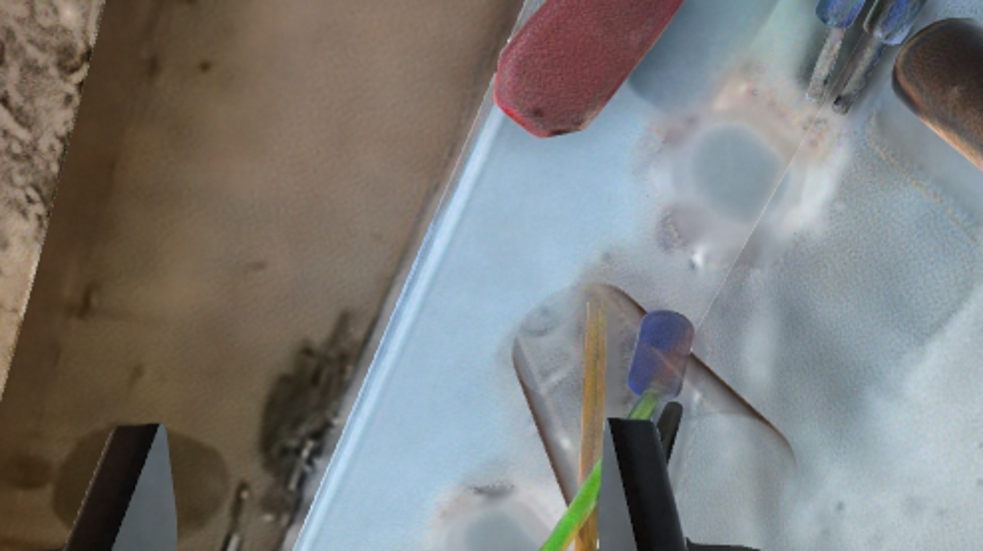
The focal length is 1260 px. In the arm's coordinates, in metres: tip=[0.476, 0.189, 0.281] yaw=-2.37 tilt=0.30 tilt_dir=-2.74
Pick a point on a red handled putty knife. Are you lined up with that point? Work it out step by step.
Red handled putty knife: pixel (560, 62)
Going straight down, the gripper lands at: (205, 3)
Gap right in the picture ~ 0.097 m
Gap up in the picture ~ -0.018 m
Picture right, in the arm's axes = (cos(yaw), sin(yaw)) = (cos(-2.37), sin(-2.37)) = (-0.717, -0.697)
Picture up, in the arm's axes = (-sin(yaw), cos(yaw)) = (0.697, -0.717)
Move = gap right * picture right + gap up * picture up = 0.097 * (-0.717, -0.697) + (-0.018) * (0.697, -0.717) = (-0.082, -0.055) m
Goal = tip + move = (0.476, 0.189) + (-0.082, -0.055) = (0.394, 0.134) m
Length of the move = sqrt((-0.082)**2 + (-0.055)**2) = 0.099 m
Lined up (within 0.02 m)? 0.099 >= 0.02, so no
